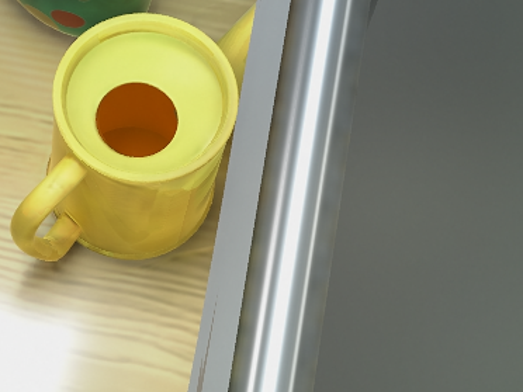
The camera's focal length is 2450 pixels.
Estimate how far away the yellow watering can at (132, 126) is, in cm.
125.3
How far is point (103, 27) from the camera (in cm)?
127.2
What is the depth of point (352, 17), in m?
0.548
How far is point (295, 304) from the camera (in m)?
0.520
